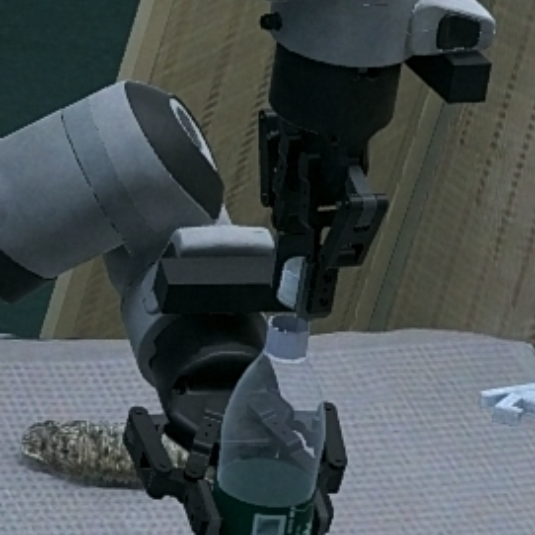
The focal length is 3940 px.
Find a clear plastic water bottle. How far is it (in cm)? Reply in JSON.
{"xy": [249, 470], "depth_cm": 238.2}
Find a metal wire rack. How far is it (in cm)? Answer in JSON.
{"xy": [506, 399], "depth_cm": 283.0}
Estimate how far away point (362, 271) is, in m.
3.916
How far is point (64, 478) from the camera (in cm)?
294.1
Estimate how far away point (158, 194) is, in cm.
251.3
